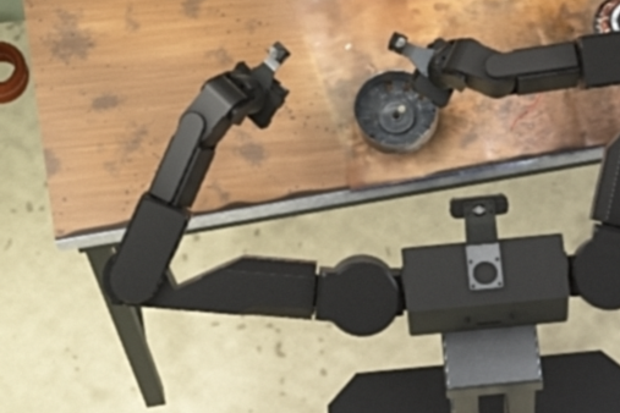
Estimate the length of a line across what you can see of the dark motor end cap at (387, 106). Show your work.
Physical size ≈ 14.7 cm
Edge pixels: (368, 79), (417, 149)
Apparent size = √((417 − 368)² + (149 − 79)²) = 85 px
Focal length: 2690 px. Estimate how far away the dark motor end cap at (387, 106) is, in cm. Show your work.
Distance from the camera = focal length × physical size ÷ apparent size = 2690 × 14.7 ÷ 85 = 465.2 cm
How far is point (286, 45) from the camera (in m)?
4.630
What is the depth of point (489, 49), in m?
4.312
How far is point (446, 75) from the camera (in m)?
4.313
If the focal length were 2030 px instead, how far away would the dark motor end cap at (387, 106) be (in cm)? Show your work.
Distance from the camera = focal length × physical size ÷ apparent size = 2030 × 14.7 ÷ 85 = 351.1 cm
